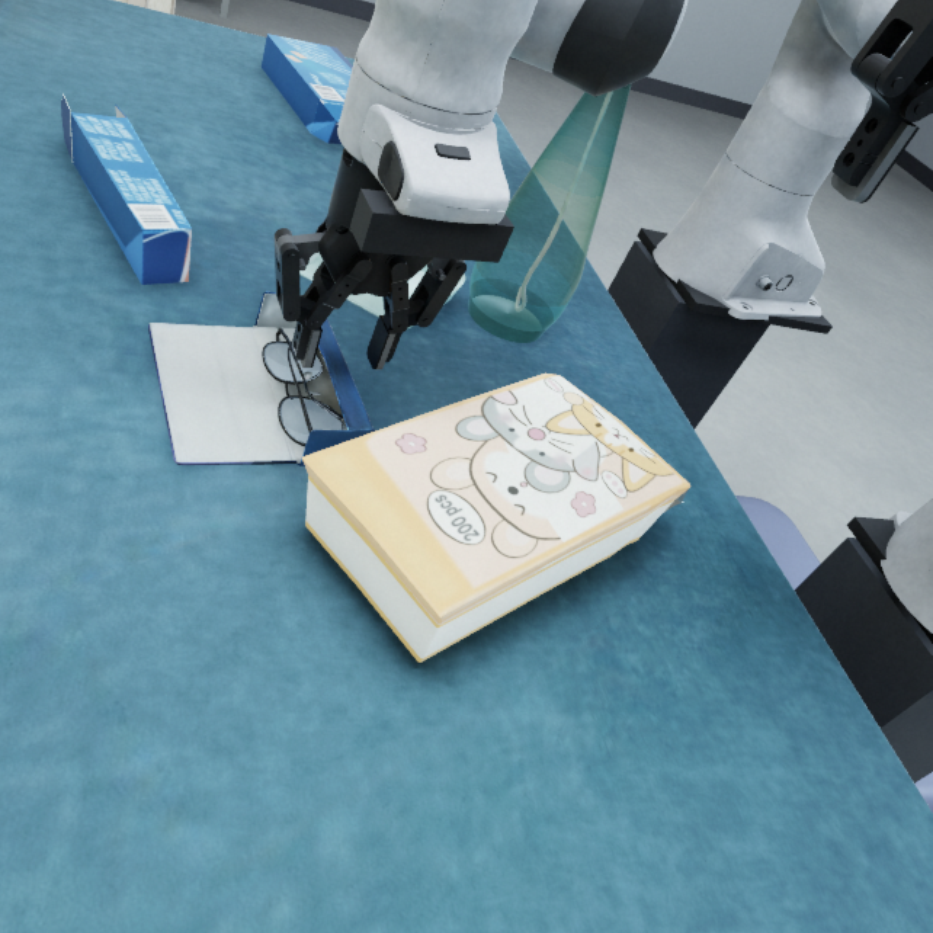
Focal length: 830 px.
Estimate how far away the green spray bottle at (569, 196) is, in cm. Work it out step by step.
Actual size ≈ 23.8 cm
Edges: (492, 335), (630, 88)
Size in the image = √((630 − 492)² + (335 − 88)²) = 283 px
Distance = focal length × actual size ÷ size in the image = 830 × 23.8 ÷ 283 = 69.8 cm
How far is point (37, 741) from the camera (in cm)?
40.8
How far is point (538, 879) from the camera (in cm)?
42.9
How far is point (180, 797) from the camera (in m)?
0.41
